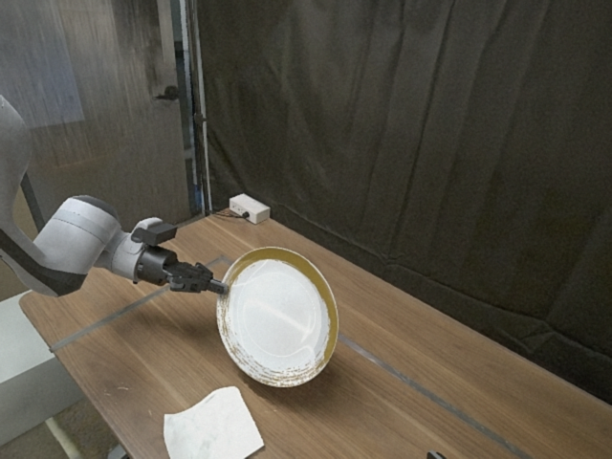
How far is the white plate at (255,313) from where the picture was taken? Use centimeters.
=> 70.0 centimetres
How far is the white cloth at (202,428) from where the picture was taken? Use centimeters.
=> 65.2 centimetres
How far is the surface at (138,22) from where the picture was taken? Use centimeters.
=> 193.0 centimetres
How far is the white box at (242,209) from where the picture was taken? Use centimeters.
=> 125.4 centimetres
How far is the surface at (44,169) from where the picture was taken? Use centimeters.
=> 187.4 centimetres
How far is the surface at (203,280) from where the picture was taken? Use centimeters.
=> 69.1 centimetres
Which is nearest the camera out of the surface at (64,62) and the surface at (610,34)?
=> The surface at (610,34)
